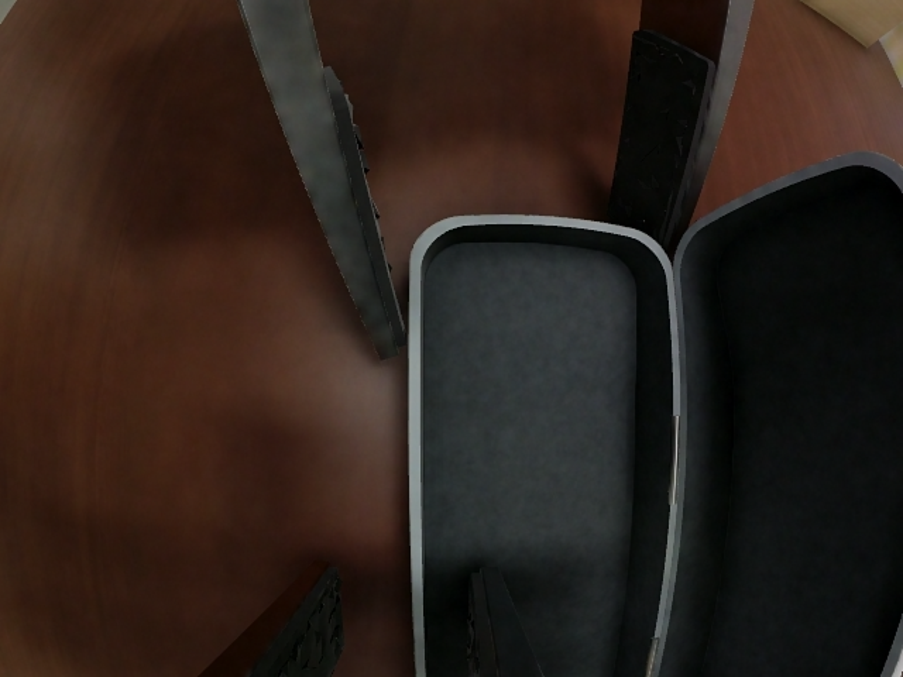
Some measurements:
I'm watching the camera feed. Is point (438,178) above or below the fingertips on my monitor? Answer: Above.
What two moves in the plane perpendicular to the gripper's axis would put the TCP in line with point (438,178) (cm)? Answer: Right by 1cm, then up by 11cm.
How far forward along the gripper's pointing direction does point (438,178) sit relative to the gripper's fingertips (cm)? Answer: ~1cm.
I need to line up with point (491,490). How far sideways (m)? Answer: Right by 0.02m.
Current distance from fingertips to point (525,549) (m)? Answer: ~0.03m.
